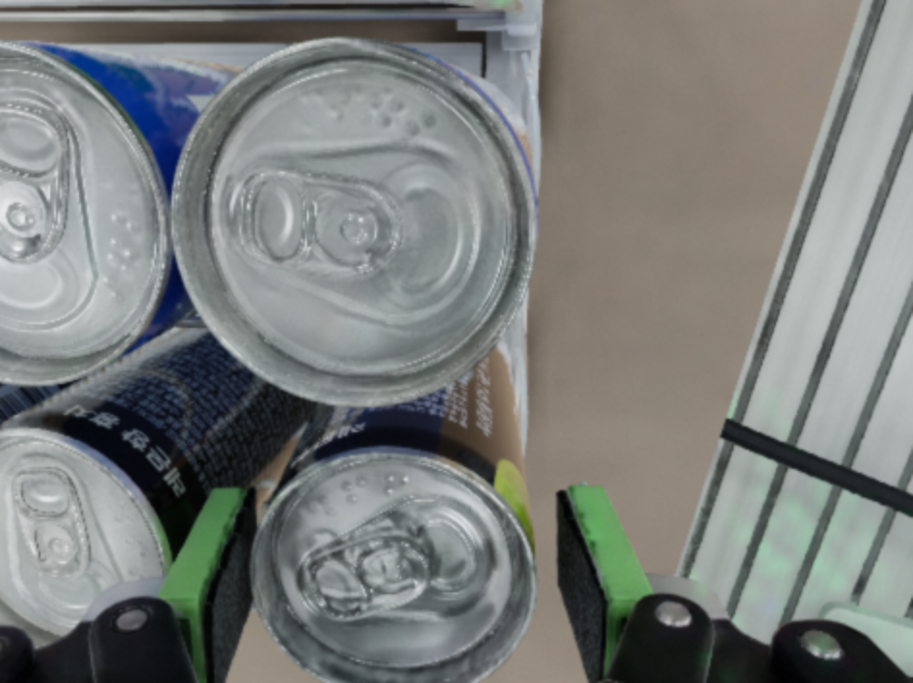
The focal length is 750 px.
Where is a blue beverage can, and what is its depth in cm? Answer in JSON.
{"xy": [70, 215], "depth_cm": 11.5}
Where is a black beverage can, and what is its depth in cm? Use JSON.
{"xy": [421, 485], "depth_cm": 13.4}
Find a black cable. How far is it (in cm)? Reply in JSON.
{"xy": [877, 487], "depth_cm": 34.1}
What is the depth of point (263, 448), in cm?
18.0
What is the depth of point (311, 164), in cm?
10.7
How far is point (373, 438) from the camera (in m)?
0.135
